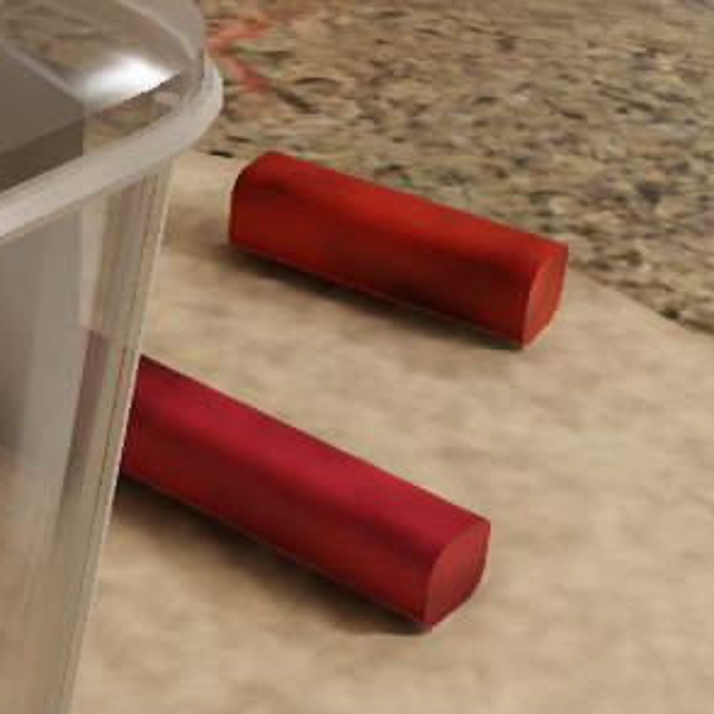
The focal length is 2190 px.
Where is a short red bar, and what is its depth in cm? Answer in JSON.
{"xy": [329, 227], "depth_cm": 43.5}
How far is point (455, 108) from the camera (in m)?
0.54
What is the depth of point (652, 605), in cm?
36.4
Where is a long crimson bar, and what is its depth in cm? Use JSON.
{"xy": [261, 455], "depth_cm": 35.8}
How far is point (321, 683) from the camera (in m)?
0.34
